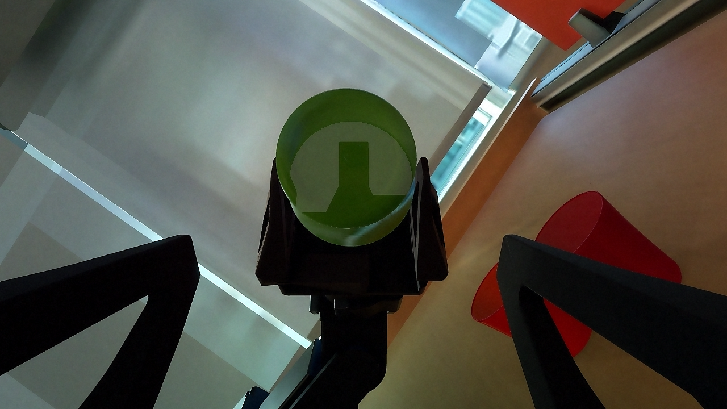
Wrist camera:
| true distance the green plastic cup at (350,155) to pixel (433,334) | 0.607 metres. |
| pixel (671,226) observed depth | 0.324 metres. |
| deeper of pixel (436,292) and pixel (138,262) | Pixel (436,292). |
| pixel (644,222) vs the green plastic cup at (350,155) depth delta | 0.213 metres. |
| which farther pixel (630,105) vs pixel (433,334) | Pixel (433,334). |
